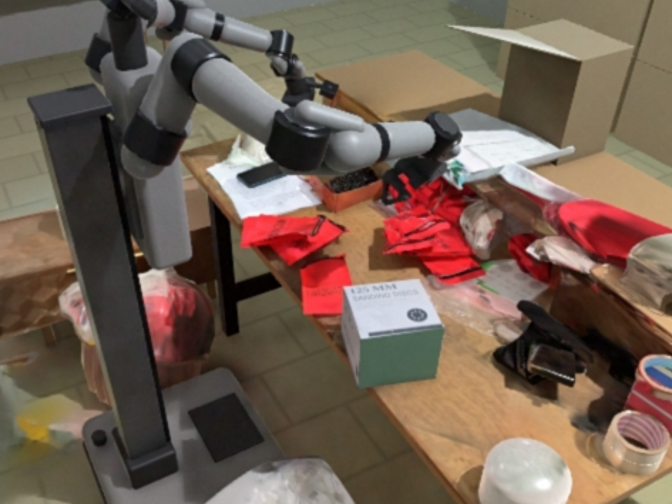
1. Which is closest to the camera between the surface at [423, 147] and the red pouch at [332, 271]?
A. the red pouch at [332, 271] B. the surface at [423, 147]
B
2. Which is closest to the camera between the surface at [97, 94] and the surface at [39, 284]?
A. the surface at [39, 284] B. the surface at [97, 94]
B
3. Which is closest to the camera between the surface at [63, 269] and the product box at [402, 313]?
A. the surface at [63, 269] B. the product box at [402, 313]
B
4. Which is closest to the camera between the surface at [131, 311] and the surface at [113, 23]?
A. the surface at [113, 23] B. the surface at [131, 311]
A
5. How far is the red pouch at [332, 271] located from the product box at [402, 313]?
A. 0.70m B. 0.46m C. 0.30m
C
